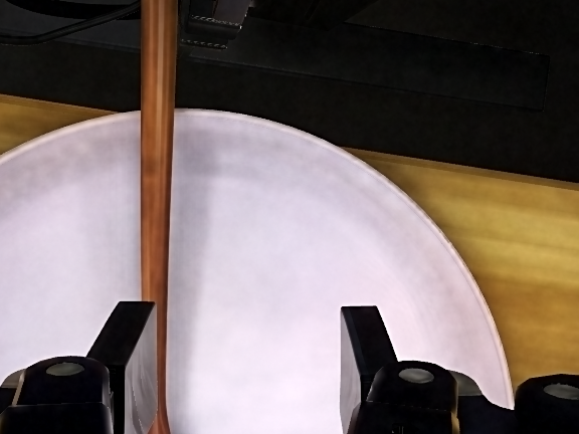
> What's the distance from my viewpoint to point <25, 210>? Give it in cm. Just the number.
32.2
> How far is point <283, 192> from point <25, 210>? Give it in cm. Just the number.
9.4
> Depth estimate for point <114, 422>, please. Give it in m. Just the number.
0.131
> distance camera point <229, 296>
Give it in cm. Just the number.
33.5
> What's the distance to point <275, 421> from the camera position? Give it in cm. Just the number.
34.0
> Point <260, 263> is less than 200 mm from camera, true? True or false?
false
